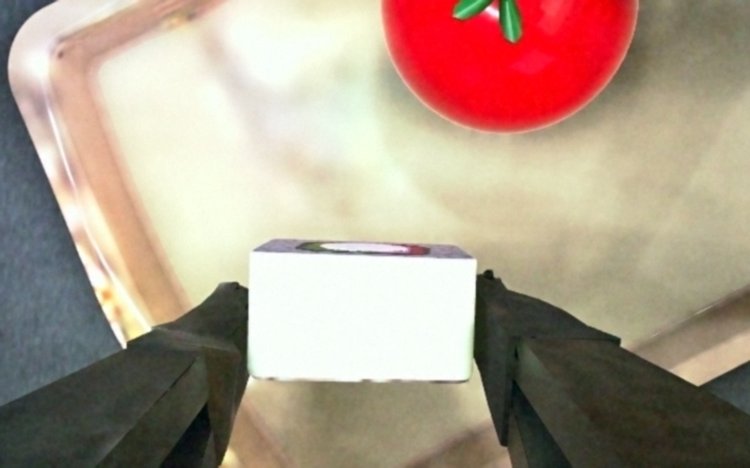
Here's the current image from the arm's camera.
Before I do anything, I need to know how wide the white block is.
A. 0.7 inches B. 1.4 inches
=> B
In this picture, how far from the camera is the white block?
A. 11.2 inches B. 5.4 inches C. 23.2 inches
=> B
